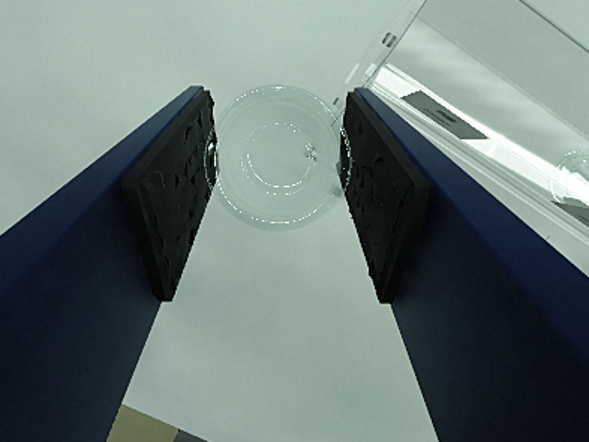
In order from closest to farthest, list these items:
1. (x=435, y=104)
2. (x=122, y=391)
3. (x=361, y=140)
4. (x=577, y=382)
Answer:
(x=577, y=382) → (x=122, y=391) → (x=361, y=140) → (x=435, y=104)

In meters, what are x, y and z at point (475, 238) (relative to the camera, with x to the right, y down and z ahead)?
(0.019, 0.001, 0.032)

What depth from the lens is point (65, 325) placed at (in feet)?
0.099

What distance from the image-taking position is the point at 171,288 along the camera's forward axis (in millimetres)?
54

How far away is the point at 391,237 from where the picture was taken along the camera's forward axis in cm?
4.9

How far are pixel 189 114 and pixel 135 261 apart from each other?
33 millimetres

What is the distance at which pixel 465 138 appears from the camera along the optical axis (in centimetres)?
18.1

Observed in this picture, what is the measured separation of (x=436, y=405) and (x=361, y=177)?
0.041 meters

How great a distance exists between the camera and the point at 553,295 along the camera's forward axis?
1.02 inches

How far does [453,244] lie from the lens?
0.036 metres

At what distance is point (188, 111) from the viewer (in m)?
0.063

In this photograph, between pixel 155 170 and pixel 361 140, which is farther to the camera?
pixel 361 140

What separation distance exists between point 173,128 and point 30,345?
41 mm

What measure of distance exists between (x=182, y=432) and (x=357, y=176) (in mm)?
962

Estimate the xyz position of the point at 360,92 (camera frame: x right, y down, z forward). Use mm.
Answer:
(17, -34, 76)

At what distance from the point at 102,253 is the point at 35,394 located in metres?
0.014

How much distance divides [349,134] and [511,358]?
0.193 ft

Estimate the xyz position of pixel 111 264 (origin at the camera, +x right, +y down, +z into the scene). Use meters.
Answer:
(-0.023, 0.005, 0.038)

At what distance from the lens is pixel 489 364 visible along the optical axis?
3.1 cm

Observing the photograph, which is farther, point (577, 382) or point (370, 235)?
point (370, 235)

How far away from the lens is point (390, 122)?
0.191ft

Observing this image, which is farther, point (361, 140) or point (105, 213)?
point (361, 140)

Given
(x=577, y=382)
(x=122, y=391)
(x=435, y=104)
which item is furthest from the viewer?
(x=435, y=104)
